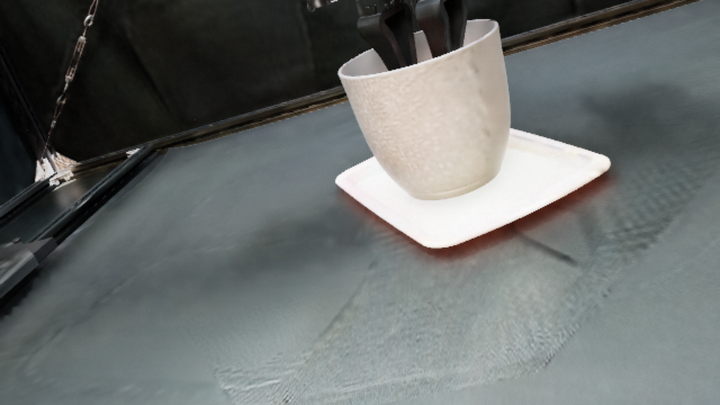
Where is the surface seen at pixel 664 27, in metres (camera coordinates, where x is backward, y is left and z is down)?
(-0.767, -0.339, -0.195)

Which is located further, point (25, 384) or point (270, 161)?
point (270, 161)

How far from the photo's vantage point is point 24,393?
1.513ft

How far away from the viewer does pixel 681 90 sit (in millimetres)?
580

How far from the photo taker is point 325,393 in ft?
1.166

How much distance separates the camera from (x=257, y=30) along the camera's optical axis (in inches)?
36.87

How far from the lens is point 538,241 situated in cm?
42.7

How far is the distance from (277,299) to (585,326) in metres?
0.211

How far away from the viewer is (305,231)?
0.562 m

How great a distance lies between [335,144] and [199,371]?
0.390 m

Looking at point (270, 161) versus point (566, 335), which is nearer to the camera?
point (566, 335)

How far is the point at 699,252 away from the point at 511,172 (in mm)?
187

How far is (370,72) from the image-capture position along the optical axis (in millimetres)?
565

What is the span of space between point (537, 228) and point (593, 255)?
0.055m

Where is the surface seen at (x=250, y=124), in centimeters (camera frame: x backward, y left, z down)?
(-96.6, 15.4, -11.0)

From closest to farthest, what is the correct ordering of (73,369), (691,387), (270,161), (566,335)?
(691,387), (566,335), (73,369), (270,161)

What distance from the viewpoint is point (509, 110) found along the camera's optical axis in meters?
0.513
